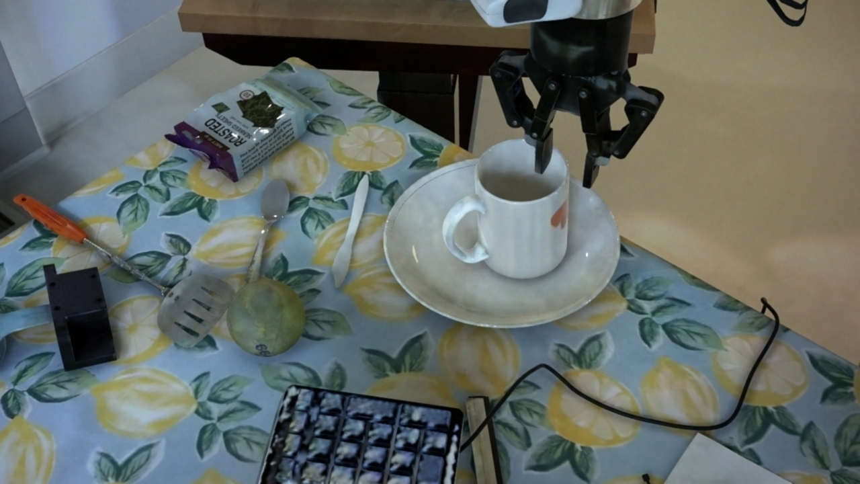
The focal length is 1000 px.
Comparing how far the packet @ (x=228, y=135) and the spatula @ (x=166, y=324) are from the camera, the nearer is the spatula.
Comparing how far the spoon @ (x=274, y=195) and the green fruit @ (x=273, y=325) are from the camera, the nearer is the green fruit.
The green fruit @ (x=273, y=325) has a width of 6.7 centimeters.
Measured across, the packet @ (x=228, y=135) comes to 9.2 centimeters.
